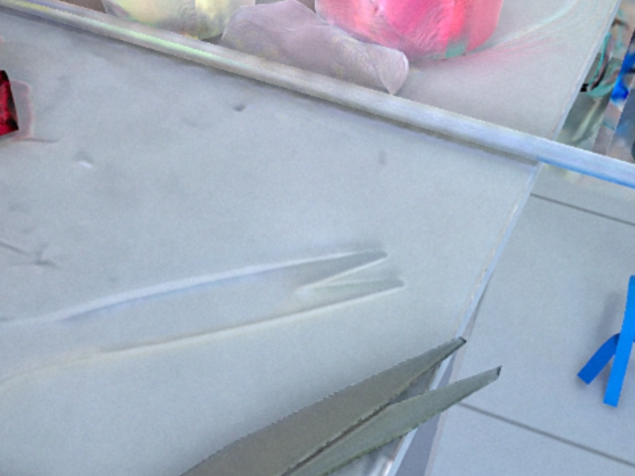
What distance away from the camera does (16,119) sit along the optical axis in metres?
0.28

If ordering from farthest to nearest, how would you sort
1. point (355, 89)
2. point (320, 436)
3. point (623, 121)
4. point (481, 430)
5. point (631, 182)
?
point (623, 121)
point (481, 430)
point (355, 89)
point (631, 182)
point (320, 436)

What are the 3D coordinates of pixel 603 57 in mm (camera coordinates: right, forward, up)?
(448, 1316, 282)

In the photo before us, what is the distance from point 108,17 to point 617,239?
3.476ft

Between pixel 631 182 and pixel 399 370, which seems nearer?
pixel 399 370

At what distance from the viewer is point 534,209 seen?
127.5cm

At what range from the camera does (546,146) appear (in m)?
0.28

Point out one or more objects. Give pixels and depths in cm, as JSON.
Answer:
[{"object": "blue ribbon", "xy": [634, 293], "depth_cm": 106.0}, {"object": "black handled scissors", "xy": [303, 446], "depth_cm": 20.2}, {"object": "crumpled translucent plastic wrap", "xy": [290, 19], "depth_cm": 30.6}]

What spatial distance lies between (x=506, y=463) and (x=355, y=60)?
0.80m

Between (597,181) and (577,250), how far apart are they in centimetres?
16.0

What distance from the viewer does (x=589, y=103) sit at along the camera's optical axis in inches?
57.24

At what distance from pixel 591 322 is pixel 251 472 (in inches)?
39.91

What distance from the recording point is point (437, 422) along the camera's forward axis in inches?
23.29

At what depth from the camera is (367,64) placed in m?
0.29

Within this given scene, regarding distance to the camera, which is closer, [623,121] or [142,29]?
[142,29]

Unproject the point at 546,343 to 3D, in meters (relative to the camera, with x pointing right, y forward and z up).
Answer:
(0.302, 1.107, -0.139)

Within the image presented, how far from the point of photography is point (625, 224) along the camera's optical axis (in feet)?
4.13

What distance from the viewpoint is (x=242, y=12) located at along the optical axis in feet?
1.00
